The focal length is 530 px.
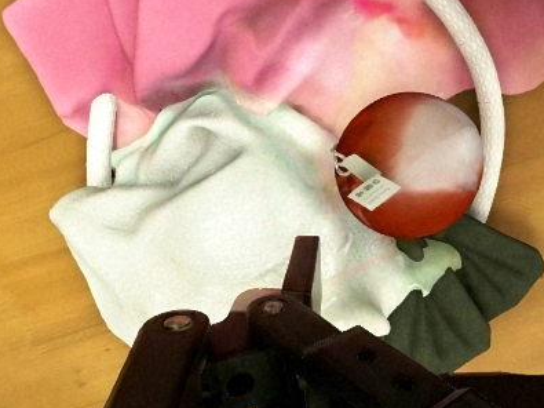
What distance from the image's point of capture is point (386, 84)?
0.959 feet

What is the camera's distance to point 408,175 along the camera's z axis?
0.779ft

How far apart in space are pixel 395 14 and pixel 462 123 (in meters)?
0.079

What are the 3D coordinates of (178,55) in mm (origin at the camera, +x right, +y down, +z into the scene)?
(-42, -68, 250)

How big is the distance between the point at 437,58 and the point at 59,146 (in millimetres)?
226

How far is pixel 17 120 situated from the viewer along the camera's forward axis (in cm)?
33.1

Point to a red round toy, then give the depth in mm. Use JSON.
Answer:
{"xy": [400, 174], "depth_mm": 239}

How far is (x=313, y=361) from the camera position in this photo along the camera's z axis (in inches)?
3.63

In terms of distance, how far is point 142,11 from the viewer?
0.246 metres

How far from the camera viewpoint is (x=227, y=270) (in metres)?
0.260

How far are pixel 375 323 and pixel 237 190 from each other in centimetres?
9.4

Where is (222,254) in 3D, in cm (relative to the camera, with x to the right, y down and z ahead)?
(-2.2, 2.4, 25.6)

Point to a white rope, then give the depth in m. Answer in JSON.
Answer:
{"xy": [484, 75], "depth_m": 0.271}

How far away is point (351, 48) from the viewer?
0.280m

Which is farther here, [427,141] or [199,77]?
[199,77]

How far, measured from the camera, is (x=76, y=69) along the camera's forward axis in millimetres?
296

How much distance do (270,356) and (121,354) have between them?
296 millimetres

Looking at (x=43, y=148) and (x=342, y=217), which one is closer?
(x=342, y=217)

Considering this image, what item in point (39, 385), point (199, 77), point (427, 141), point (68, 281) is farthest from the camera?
point (39, 385)
